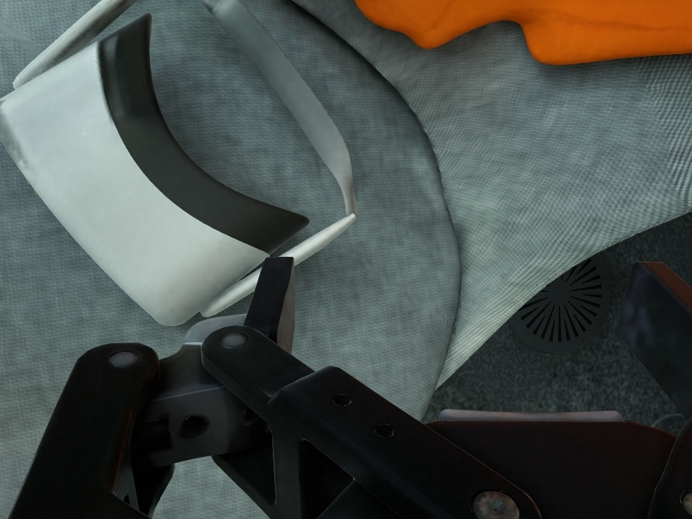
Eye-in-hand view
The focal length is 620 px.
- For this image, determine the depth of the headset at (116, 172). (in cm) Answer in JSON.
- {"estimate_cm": 34.9}
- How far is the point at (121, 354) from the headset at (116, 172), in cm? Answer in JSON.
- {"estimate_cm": 26.5}
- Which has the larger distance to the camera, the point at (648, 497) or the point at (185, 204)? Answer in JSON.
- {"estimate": "point at (185, 204)"}
